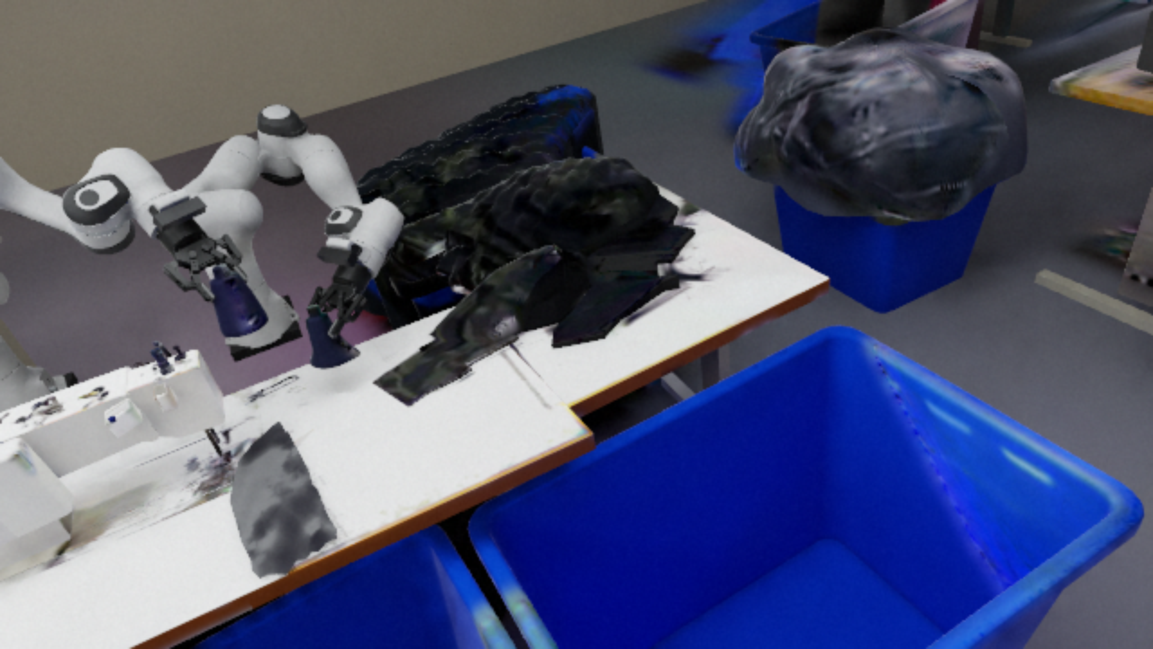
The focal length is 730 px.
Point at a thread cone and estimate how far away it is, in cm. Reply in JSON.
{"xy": [335, 354], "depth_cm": 157.6}
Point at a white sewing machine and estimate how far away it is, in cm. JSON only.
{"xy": [26, 469], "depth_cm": 124.2}
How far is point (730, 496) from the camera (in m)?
1.79
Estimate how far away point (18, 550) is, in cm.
135.7
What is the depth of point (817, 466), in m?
1.92
